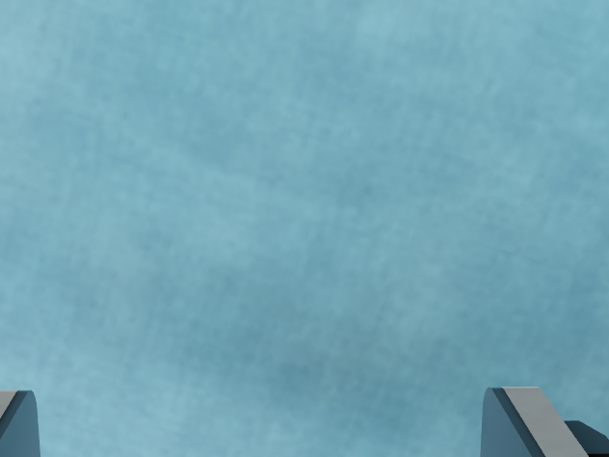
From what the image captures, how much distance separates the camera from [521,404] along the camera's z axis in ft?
0.458

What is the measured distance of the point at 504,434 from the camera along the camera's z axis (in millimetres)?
138

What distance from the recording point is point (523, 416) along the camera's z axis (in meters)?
0.136

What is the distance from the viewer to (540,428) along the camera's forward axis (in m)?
0.132

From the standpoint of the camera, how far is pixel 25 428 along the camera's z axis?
14.0 cm

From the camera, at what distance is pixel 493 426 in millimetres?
144
